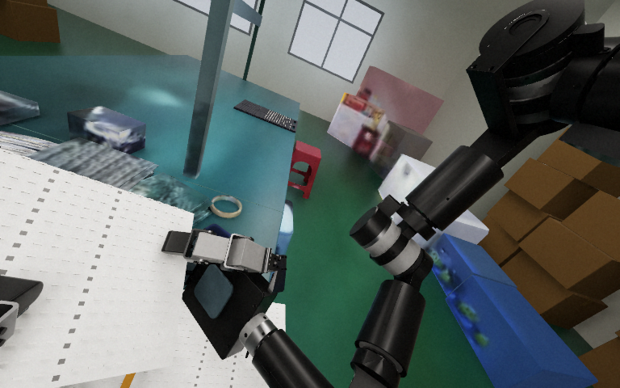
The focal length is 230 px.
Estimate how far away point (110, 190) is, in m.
0.243
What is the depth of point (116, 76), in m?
1.170
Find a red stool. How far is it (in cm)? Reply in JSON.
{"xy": [307, 157], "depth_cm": 220.7}
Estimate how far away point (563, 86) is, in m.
0.269
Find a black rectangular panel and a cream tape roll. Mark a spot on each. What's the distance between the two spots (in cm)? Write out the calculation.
Black rectangular panel: at (285, 124), depth ≈ 158.7 cm
Cream tape roll: at (234, 200), depth ≈ 71.5 cm
Offset in the image plane ≈ 49.8 cm
Depth offset = 158.7 - 71.5 = 87.2 cm
Total distance = √(offset in the image plane² + depth offset²) = √(49.8² + 87.2²) = 100.4 cm
